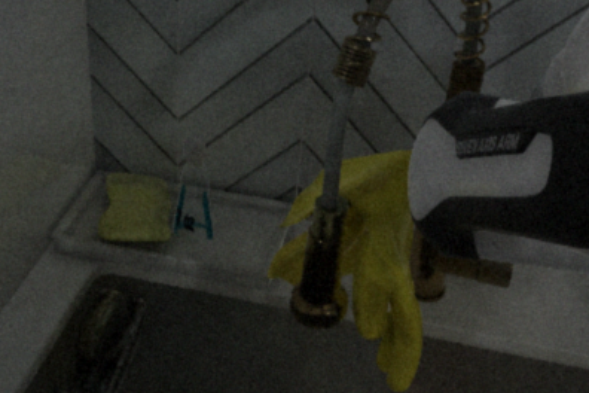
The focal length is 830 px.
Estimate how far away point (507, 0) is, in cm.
81.3
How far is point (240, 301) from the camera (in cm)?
90.7
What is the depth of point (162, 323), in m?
0.95
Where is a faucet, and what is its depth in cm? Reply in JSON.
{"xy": [322, 289], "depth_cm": 68.9}
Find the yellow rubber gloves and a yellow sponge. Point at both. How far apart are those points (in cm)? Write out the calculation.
Yellow rubber gloves: at (385, 243), depth ≈ 67.9 cm
Yellow sponge: at (149, 203), depth ≈ 96.3 cm
Difference across the image ≈ 22.2 cm
Depth difference = 96.3 - 67.9 = 28.4 cm
Distance = √(difference across the image² + depth difference²) = √(22.2² + 28.4²) = 36.0 cm
